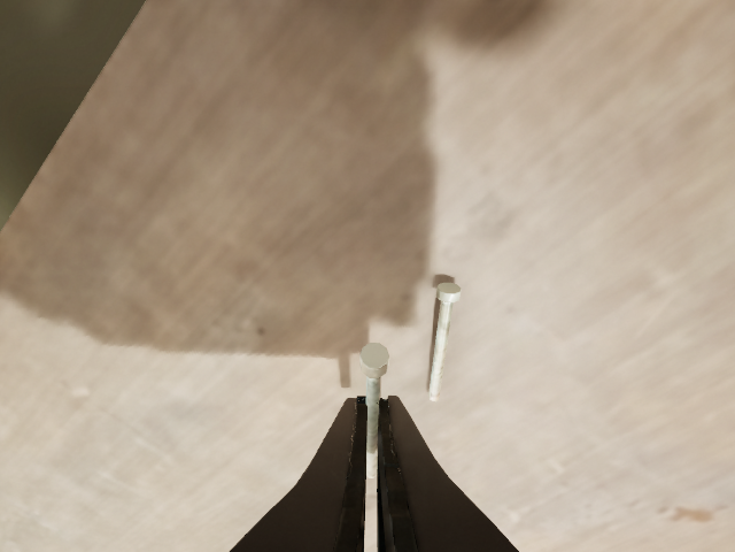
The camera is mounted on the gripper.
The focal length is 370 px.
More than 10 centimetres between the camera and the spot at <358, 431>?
no
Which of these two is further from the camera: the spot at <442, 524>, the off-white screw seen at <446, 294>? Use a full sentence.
Given the spot at <442, 524> and the off-white screw seen at <446, 294>, the farther one from the lens is the off-white screw seen at <446, 294>.
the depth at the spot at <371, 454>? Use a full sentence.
The distance between the lens and the spot at <371, 454> is 9.7 centimetres.
